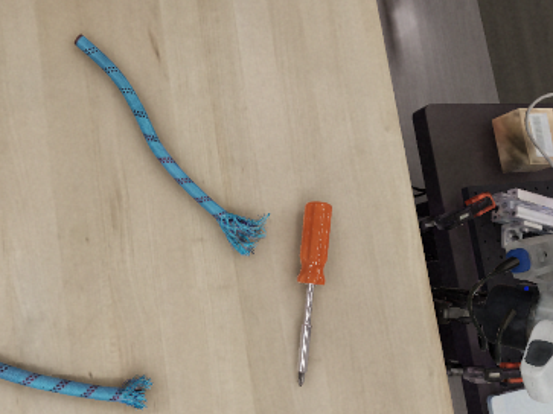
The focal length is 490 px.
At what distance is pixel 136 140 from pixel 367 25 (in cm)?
33.2

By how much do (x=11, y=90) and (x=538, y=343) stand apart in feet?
1.991

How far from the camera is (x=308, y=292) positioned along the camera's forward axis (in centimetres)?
51.5

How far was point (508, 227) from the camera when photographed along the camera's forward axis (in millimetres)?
822

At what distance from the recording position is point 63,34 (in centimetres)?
47.3

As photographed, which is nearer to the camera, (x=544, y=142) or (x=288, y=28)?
(x=288, y=28)

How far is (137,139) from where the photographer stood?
1.591ft

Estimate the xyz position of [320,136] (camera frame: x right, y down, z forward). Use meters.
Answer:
(0.045, -0.079, 0.578)

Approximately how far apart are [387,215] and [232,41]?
0.264 meters

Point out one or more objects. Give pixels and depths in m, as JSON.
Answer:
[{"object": "small carton", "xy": [517, 154], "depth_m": 0.849}, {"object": "orange screwdriver", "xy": [316, 216], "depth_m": 0.516}]

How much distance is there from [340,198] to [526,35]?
1.879 metres

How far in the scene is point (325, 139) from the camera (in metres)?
0.580

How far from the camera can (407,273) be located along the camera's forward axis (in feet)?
1.938

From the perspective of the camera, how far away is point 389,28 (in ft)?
6.001

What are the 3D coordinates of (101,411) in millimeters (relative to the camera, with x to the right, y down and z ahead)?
(-160, 186, 419)

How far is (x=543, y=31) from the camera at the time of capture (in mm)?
2156
